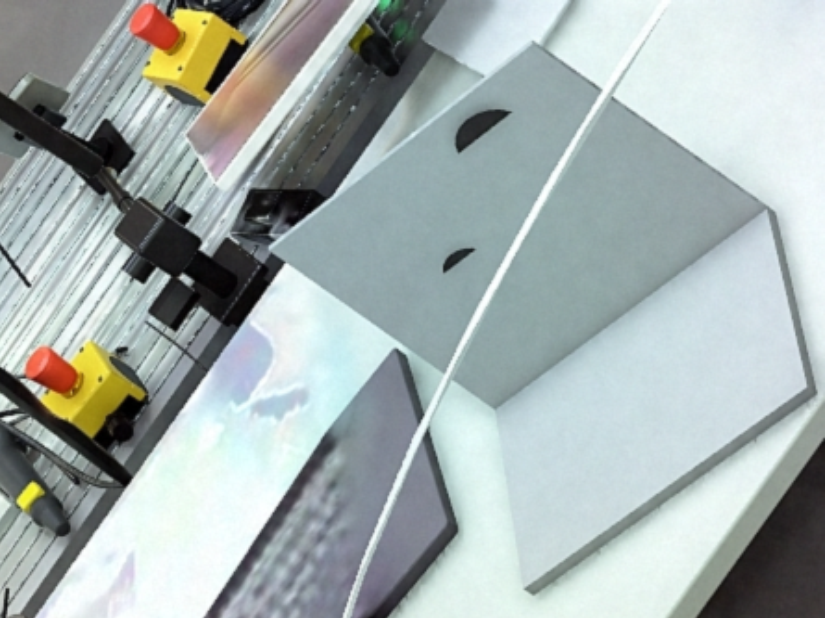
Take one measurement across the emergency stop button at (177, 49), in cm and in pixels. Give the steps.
Physical span ~ 8.5 cm
Endpoints: (154, 83), (205, 11)
Span in pixels = sqrt((205 - 154)**2 + (83 - 11)**2) = 88 px
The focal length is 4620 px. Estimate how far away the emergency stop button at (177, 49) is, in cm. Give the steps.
Distance = focal length * physical span / span in pixels = 4620 * 8.5 / 88 = 446.2 cm
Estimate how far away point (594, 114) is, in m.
3.285
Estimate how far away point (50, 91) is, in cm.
436.6
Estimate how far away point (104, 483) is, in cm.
416.7
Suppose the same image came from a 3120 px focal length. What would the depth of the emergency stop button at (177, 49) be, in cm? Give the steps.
Distance = focal length * physical span / span in pixels = 3120 * 8.5 / 88 = 301.4 cm
